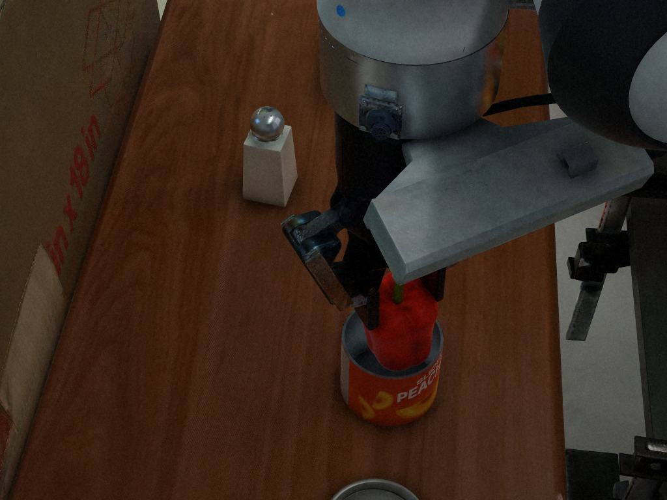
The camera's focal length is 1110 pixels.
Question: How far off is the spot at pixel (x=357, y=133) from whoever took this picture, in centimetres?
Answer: approx. 53.5 centimeters

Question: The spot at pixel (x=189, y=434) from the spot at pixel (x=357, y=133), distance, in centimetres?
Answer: approx. 27.6 centimeters

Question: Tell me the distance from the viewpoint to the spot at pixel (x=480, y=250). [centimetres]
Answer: approx. 49.9 centimeters

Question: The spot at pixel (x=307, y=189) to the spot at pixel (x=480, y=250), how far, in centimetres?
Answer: approx. 37.7 centimeters

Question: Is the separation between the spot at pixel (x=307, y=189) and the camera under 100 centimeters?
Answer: yep

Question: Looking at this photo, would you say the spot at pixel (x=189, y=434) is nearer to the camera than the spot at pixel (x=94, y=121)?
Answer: yep

